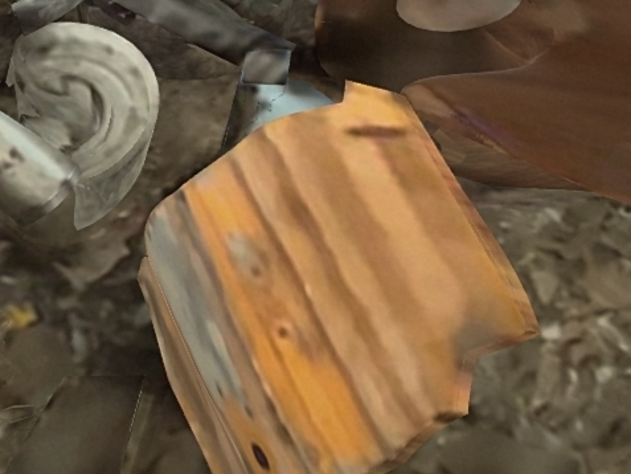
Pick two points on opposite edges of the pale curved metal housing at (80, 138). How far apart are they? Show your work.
Physical size ≈ 7.8 cm
Endpoints: (16, 94), (137, 178)
Size in the image = √((137 − 16)² + (178 − 94)²) = 147 px
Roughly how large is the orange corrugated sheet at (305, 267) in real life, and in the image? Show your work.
Physical size ≈ 12.8 cm
Endpoints: (240, 141), (406, 460)
Size in the image = √((406 − 240)² + (460 − 141)²) = 360 px
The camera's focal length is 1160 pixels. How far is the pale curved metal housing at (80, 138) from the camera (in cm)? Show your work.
Depth = focal length × physical size / size in the image = 1160 × 7.8 / 147 = 61.6 cm
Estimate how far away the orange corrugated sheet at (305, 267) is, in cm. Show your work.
Depth = focal length × physical size / size in the image = 1160 × 12.8 / 360 = 41.2 cm
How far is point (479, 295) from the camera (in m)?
0.422
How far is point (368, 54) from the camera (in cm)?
59.5
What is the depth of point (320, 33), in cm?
59.4
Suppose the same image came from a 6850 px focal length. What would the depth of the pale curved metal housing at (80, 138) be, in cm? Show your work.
Depth = focal length × physical size / size in the image = 6850 × 7.8 / 147 = 363.5 cm
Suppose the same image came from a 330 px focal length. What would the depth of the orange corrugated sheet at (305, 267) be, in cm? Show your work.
Depth = focal length × physical size / size in the image = 330 × 12.8 / 360 = 11.7 cm
